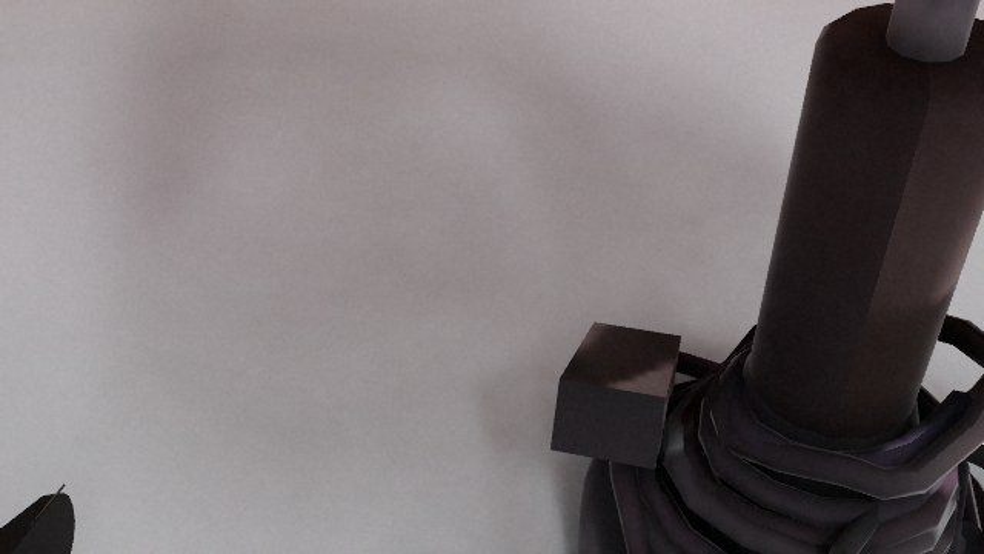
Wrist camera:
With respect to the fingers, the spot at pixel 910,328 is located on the right.
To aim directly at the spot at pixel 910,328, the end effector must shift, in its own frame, down.
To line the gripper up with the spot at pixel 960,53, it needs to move 7.2 cm right.
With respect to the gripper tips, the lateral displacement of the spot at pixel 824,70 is 5.0 cm right.
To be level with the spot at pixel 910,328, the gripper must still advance 6.9 cm.
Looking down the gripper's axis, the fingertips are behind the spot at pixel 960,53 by 7.0 cm.
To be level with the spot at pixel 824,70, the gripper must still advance 7.2 cm.
